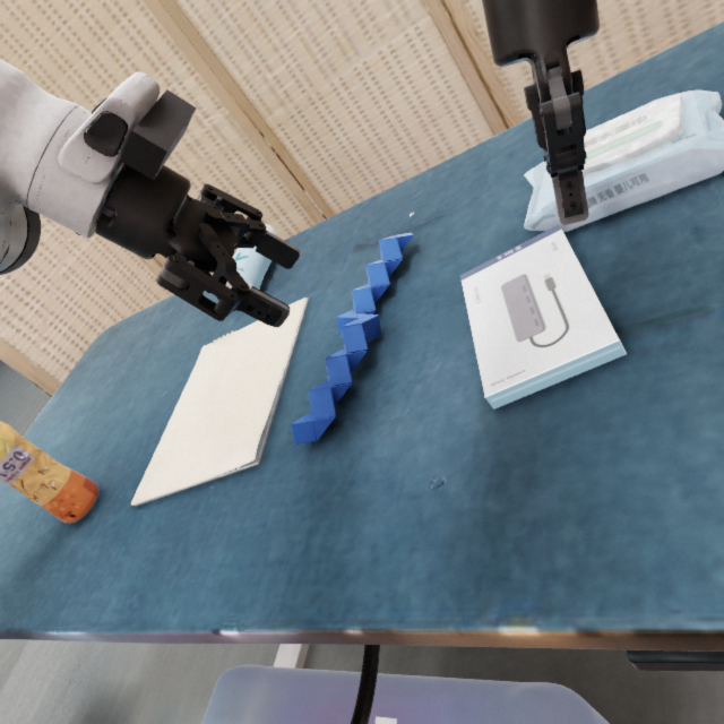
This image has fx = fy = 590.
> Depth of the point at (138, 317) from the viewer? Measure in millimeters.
1298
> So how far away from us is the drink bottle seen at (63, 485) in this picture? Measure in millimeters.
780
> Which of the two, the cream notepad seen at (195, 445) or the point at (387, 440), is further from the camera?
cream notepad seen at (195, 445)
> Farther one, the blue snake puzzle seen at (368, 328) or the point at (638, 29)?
point at (638, 29)
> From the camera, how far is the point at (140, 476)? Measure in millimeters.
789
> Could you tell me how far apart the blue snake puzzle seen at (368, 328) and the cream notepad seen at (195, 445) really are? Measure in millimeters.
275
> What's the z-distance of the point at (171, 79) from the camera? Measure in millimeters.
1298
